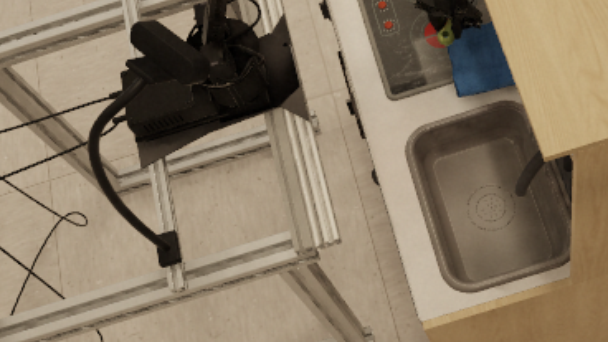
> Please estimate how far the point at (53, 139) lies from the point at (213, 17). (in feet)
2.3 feet
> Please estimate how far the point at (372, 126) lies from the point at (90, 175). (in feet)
2.5 feet
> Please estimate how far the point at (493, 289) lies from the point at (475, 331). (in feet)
0.3 feet
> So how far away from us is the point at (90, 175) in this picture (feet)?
6.3 feet
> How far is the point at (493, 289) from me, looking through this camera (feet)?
4.1 feet
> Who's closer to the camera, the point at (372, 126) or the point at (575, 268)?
The point at (575, 268)
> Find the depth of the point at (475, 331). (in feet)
4.3 feet
